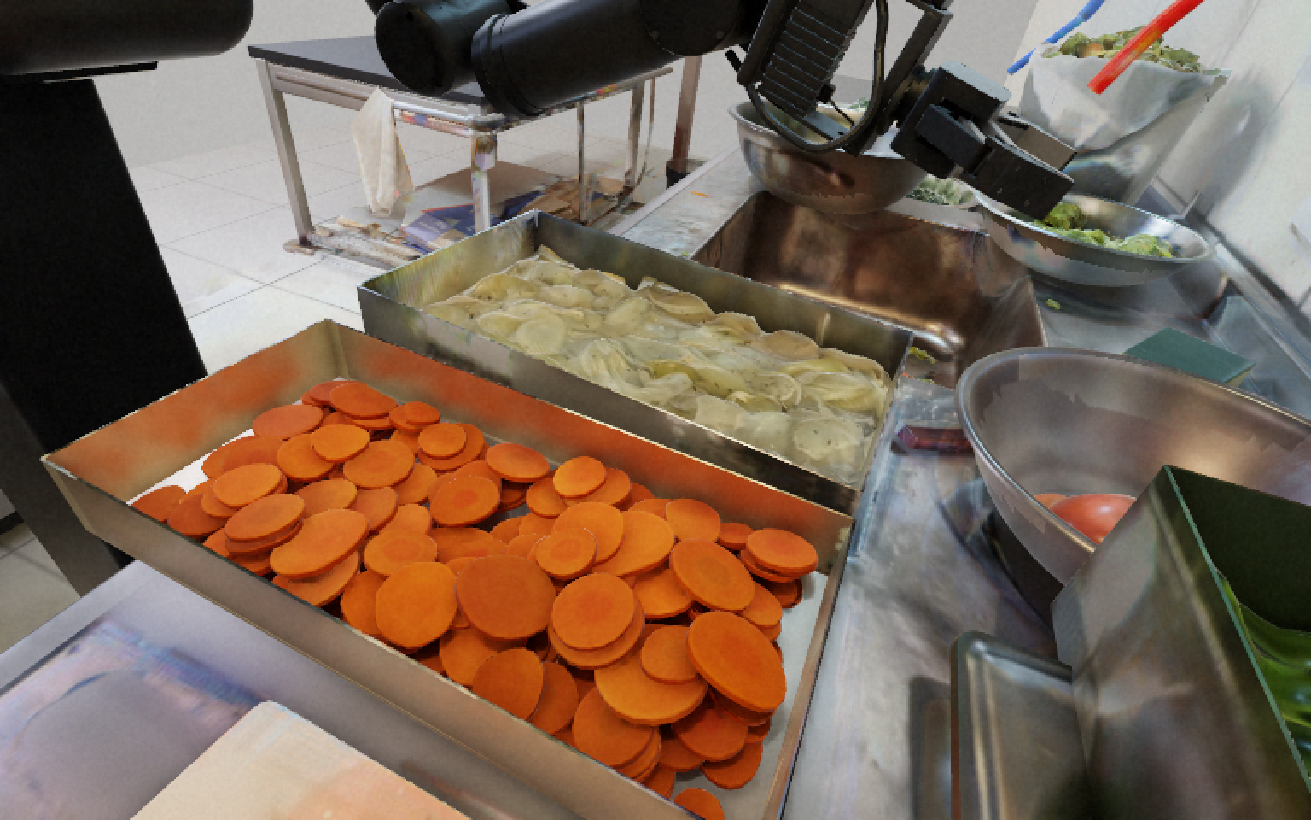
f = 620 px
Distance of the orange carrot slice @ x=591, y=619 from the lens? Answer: About 26.7 cm from the camera.
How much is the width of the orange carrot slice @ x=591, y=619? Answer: Roughly 3.7 cm.
